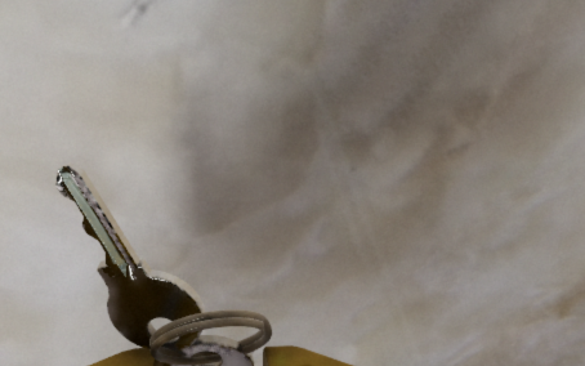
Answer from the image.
Input: Which one is more distant from the lens: the point at (205, 40) or the point at (317, 306)?
Output: the point at (317, 306)
Input: is the point at (512, 271) behind the metal keys at (179, 346) depth-wise
Output: yes
Input: Guess how far the point at (490, 4) is from the lens.
Output: ~11.3 centimetres
Input: Estimate the distance between the camera and the point at (26, 161).
Output: ~11.6 centimetres
